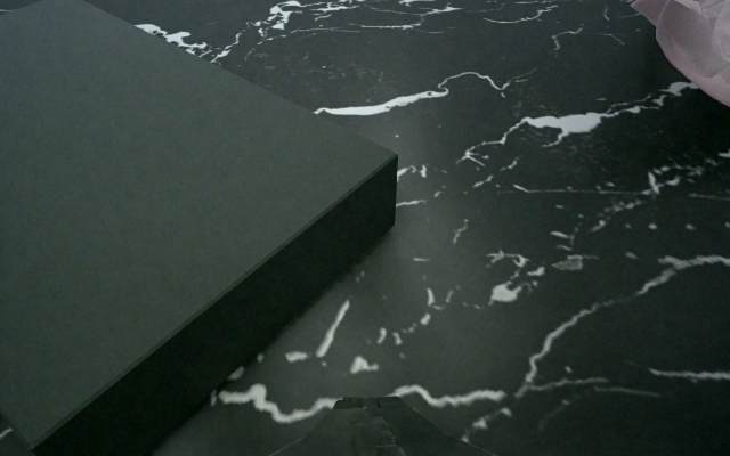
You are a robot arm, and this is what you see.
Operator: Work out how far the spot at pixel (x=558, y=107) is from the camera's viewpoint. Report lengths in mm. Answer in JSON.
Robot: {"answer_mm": 197}
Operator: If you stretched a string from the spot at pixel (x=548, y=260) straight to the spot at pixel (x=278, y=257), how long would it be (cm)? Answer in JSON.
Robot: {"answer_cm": 7.6}
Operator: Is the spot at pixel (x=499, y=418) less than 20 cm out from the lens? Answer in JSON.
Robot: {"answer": true}
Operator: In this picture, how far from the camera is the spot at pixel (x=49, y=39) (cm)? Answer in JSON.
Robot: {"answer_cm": 17.7}
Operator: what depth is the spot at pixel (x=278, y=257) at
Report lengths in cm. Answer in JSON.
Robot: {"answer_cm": 11.2}
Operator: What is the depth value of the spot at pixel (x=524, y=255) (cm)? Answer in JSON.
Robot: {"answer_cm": 14.7}
